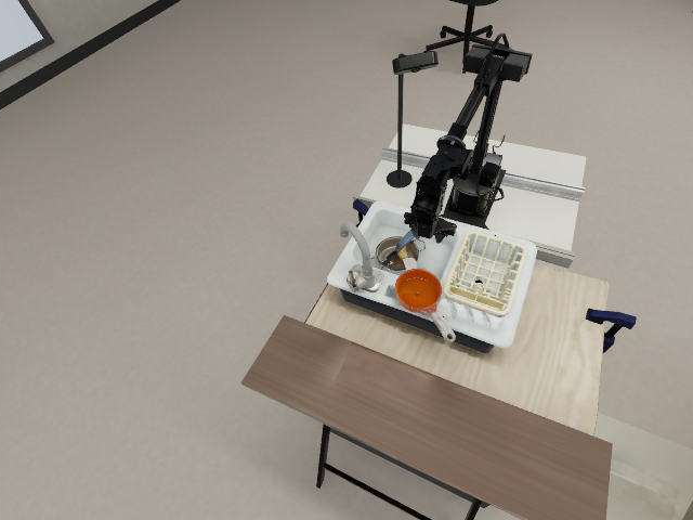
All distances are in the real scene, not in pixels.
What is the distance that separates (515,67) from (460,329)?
18.61 inches

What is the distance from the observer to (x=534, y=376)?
762 mm

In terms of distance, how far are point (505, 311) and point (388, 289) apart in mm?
233

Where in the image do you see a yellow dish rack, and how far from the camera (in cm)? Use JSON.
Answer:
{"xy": [456, 295], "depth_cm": 78.4}

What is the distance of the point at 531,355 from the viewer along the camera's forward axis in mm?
787

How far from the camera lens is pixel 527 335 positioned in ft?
2.670

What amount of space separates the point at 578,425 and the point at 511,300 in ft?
0.807

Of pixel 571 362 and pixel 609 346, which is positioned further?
pixel 609 346

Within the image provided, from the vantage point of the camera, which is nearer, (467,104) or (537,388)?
(467,104)

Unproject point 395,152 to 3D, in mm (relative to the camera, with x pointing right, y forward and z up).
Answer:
(150, 1180, 326)

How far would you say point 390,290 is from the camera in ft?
2.750

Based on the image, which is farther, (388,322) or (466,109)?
(388,322)

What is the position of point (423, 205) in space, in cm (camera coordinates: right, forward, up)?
(13.2, 66.2, 9.3)

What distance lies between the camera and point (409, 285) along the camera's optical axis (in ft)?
2.648

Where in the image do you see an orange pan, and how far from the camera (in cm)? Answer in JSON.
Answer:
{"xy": [410, 290], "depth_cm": 80.0}

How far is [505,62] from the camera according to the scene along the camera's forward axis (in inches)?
26.23

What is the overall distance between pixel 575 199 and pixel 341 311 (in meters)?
0.688

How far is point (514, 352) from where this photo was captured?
79.4cm

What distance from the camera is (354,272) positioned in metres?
0.841
